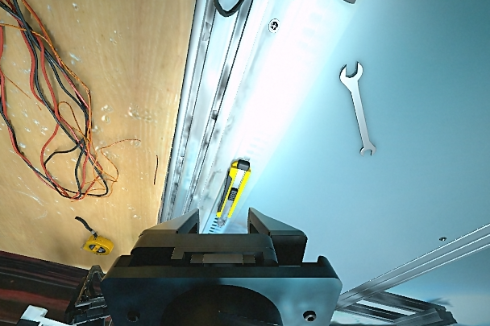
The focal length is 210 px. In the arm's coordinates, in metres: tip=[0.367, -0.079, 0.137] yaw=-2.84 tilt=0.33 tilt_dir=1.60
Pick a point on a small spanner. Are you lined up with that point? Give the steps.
Small spanner: at (346, 82)
Where the gripper would land: (233, 140)
Offset right in the image ~ 0.117 m
Offset up in the image ~ 0.078 m
Image right, in the arm's axes = (cos(yaw), sin(yaw)) = (cos(-2.84), sin(-2.84)) = (-0.955, -0.297)
Image up, in the arm's axes = (-sin(yaw), cos(yaw)) = (0.297, -0.955)
Move = offset right * image right + offset up * image up = 0.117 * (-0.955, -0.297) + 0.078 * (0.297, -0.955) = (-0.089, -0.109) m
Goal = tip + move = (0.367, -0.079) + (-0.089, -0.109) = (0.278, -0.188) m
Length of the move = sqrt((-0.089)**2 + (-0.109)**2) = 0.141 m
Lined up (within 0.02 m)? 0.141 >= 0.02, so no
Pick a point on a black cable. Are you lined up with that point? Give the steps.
Black cable: at (40, 93)
Where the gripper would land: (233, 140)
Offset right in the image ~ -0.243 m
Offset up in the image ~ 0.053 m
Image right, in the arm's axes = (cos(yaw), sin(yaw)) = (cos(-2.84), sin(-2.84)) = (-0.955, -0.297)
Image up, in the arm's axes = (-sin(yaw), cos(yaw)) = (0.297, -0.955)
Move = offset right * image right + offset up * image up = -0.243 * (-0.955, -0.297) + 0.053 * (0.297, -0.955) = (0.248, 0.022) m
Goal = tip + move = (0.367, -0.079) + (0.248, 0.022) = (0.615, -0.057) m
Length of the move = sqrt(0.248**2 + 0.022**2) = 0.249 m
Lined up (within 0.02 m)? 0.249 >= 0.02, so no
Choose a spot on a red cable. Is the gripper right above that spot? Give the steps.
Red cable: at (2, 80)
Where the gripper would land: (233, 140)
Offset right in the image ~ -0.290 m
Offset up in the image ~ 0.065 m
Image right, in the arm's axes = (cos(yaw), sin(yaw)) = (cos(-2.84), sin(-2.84)) = (-0.955, -0.297)
Image up, in the arm's axes = (-sin(yaw), cos(yaw)) = (0.297, -0.955)
Move = offset right * image right + offset up * image up = -0.290 * (-0.955, -0.297) + 0.065 * (0.297, -0.955) = (0.296, 0.024) m
Goal = tip + move = (0.367, -0.079) + (0.296, 0.024) = (0.663, -0.055) m
Length of the move = sqrt(0.296**2 + 0.024**2) = 0.297 m
Lined up (within 0.02 m)? 0.297 >= 0.02, so no
